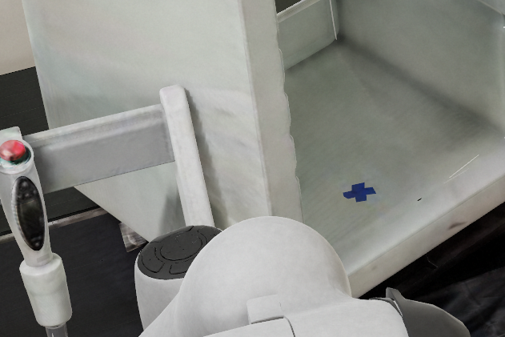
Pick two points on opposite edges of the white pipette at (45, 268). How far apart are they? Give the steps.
Physical size ≈ 3.5 cm
Edge pixels: (21, 275), (63, 264)
Apparent size = √((63 − 21)² + (275 − 264)²) = 43 px
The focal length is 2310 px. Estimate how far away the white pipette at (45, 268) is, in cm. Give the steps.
Depth = focal length × physical size / apparent size = 2310 × 3.5 / 43 = 188.0 cm
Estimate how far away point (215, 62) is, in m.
1.850
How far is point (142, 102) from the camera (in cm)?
198.5
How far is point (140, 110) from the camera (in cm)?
190.2
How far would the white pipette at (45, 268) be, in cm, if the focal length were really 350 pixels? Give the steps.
Depth = focal length × physical size / apparent size = 350 × 3.5 / 43 = 28.5 cm
